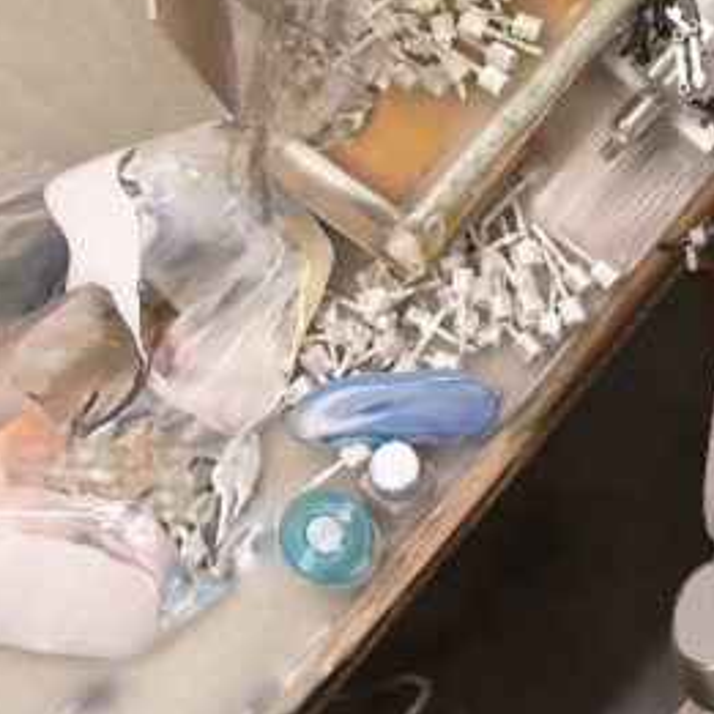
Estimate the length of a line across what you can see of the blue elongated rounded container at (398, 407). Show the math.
Real size ≈ 17.9 cm
Opposite edges: (287, 412), (500, 403)
Apparent size = √((500 - 287)² + (412 - 403)²) = 213 px
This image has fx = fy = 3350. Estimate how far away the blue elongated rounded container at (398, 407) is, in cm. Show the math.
Depth = focal length × real size / apparent size = 3350 × 17.9 / 213 = 281.5 cm
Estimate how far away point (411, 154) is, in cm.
279.4
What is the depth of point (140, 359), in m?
2.819
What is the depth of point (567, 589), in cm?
348.4
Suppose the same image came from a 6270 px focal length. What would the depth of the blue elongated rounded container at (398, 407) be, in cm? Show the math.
Depth = focal length × real size / apparent size = 6270 × 17.9 / 213 = 526.9 cm
